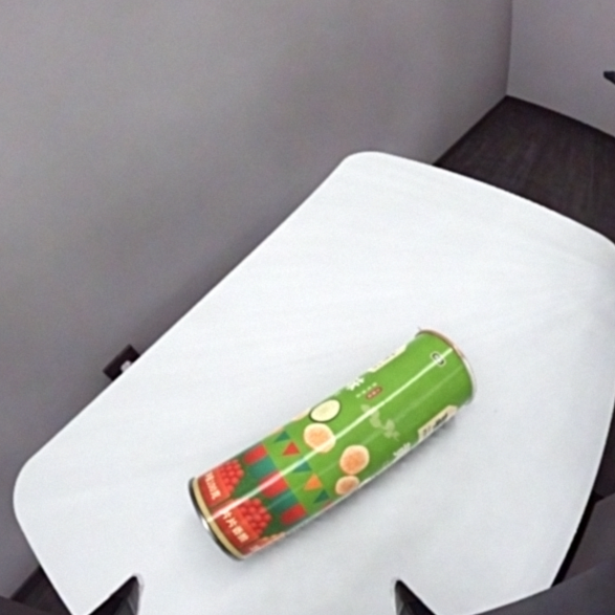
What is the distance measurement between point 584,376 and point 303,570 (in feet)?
0.994

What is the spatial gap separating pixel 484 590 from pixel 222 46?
861mm

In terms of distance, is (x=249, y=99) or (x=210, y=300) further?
(x=249, y=99)

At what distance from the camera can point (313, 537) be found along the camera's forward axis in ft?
0.735

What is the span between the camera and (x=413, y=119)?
1305mm

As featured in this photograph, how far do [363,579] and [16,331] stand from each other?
63.5cm

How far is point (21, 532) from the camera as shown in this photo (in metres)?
0.584

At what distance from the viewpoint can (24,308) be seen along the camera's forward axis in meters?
0.485

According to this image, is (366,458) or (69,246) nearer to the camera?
(366,458)

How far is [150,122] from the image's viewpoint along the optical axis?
542mm

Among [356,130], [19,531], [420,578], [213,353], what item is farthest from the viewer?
[356,130]

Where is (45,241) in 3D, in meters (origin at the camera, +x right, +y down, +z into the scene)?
(-0.425, -0.120, 0.478)

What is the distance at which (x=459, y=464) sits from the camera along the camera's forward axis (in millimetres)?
246

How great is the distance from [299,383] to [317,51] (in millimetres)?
849

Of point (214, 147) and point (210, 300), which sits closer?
point (210, 300)

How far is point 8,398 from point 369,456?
67.3cm

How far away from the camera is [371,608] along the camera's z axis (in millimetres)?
185

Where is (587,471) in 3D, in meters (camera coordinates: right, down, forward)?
(0.240, 0.128, 0.218)

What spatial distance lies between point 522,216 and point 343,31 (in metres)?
0.744

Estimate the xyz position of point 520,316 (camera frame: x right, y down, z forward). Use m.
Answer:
(0.217, 0.005, 0.325)

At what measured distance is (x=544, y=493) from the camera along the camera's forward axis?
0.710ft

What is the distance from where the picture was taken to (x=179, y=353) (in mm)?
347

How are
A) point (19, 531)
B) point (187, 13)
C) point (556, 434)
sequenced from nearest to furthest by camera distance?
point (556, 434) → point (187, 13) → point (19, 531)
